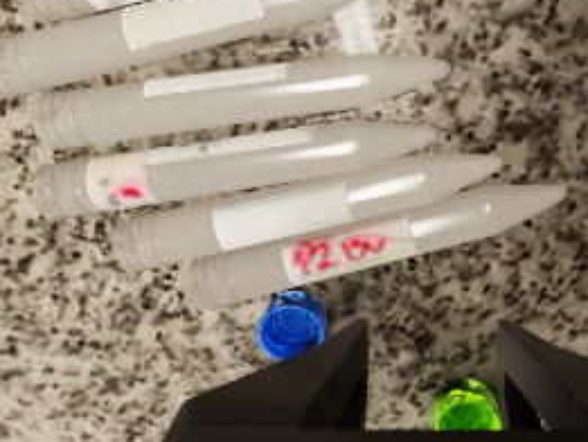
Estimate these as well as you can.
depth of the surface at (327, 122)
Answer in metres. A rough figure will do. approx. 0.21 metres
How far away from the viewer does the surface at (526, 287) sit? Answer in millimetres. approx. 219 millimetres
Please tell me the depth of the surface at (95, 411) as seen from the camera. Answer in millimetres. approx. 263 millimetres
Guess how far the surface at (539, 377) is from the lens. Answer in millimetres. approx. 119 millimetres
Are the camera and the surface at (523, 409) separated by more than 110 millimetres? yes
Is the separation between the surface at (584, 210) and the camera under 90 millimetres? no
